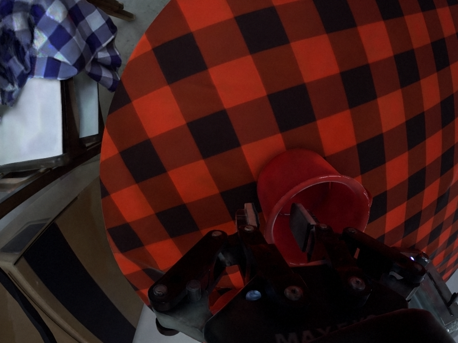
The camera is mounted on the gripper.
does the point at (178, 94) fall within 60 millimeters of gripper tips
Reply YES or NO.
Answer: NO
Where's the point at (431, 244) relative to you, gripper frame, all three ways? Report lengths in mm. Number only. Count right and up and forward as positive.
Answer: (374, -143, 88)
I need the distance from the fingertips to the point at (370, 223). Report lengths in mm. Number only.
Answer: 188
